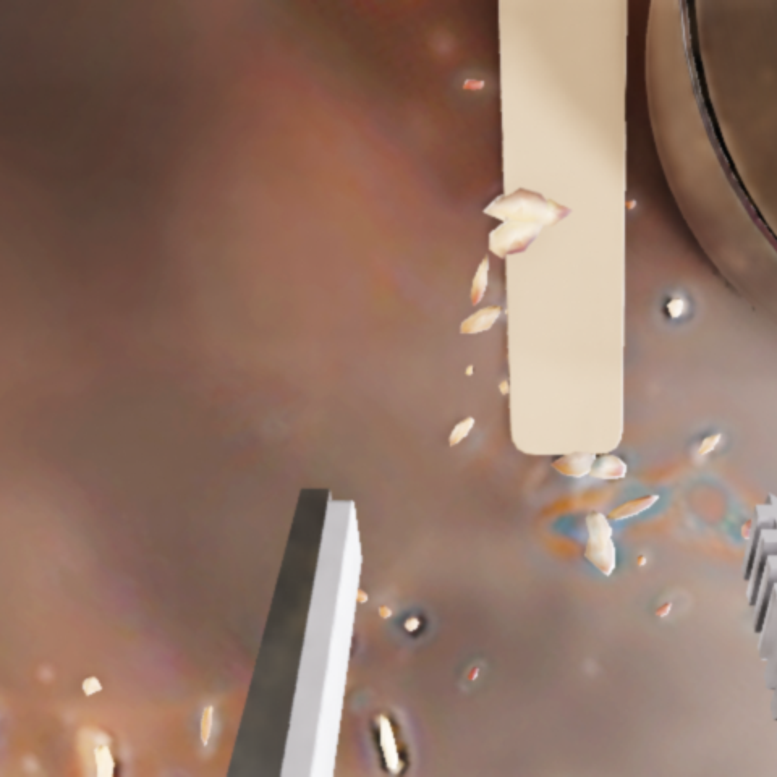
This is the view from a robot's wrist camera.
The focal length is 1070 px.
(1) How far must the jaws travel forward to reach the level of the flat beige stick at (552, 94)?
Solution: about 14.1 cm
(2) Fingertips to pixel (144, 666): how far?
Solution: about 15.6 cm
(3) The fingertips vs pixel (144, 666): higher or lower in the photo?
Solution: higher
